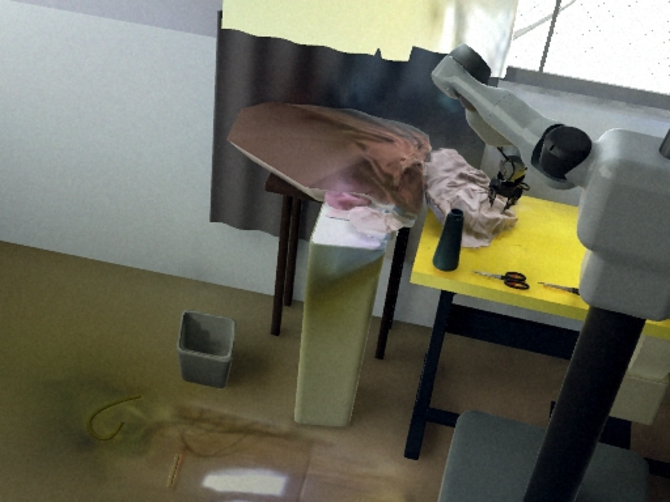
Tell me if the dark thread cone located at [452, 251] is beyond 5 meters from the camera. nope
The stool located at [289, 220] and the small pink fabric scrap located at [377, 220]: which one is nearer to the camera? the small pink fabric scrap
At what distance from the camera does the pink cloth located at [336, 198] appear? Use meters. 2.82 meters
